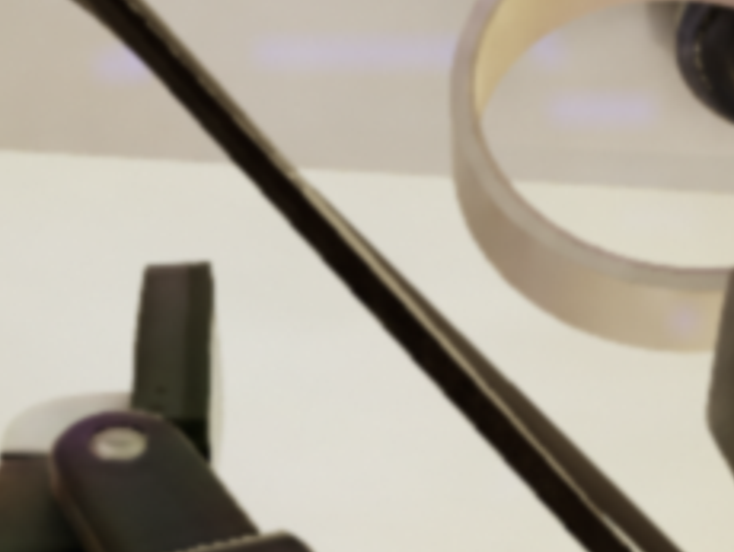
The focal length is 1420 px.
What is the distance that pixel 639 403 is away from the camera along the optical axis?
37.63 inches

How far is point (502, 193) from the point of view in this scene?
255 mm

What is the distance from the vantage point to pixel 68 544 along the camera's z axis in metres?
0.112

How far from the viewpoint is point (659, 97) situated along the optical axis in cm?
34.2

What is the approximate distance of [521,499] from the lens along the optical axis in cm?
123.9

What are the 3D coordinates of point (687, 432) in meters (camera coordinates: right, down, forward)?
(0.219, 0.108, 0.996)

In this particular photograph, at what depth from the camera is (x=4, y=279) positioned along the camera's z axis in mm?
923

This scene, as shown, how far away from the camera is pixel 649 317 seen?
0.832 feet

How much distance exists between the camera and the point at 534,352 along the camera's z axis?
35.31 inches

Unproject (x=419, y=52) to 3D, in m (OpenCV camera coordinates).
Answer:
(0.012, -0.053, 0.343)

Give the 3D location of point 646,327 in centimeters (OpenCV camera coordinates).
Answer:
(4.9, 0.9, 25.7)

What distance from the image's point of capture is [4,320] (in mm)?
1005

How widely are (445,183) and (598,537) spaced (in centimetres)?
66.4
